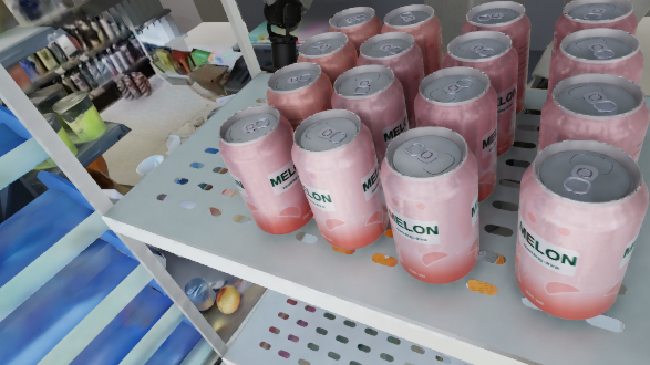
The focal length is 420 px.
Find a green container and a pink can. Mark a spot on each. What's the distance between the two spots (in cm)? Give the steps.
Green container: at (90, 123), depth ≈ 120.9 cm
Pink can: at (589, 257), depth ≈ 23.6 cm
Difference across the image ≈ 86.3 cm
Depth difference = 120.9 - 23.6 = 97.3 cm
Straight-line distance = sqrt(difference across the image^2 + depth difference^2) = sqrt(86.3^2 + 97.3^2) = 130.1 cm
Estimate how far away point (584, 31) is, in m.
0.35
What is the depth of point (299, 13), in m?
0.94
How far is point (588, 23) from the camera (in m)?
0.36
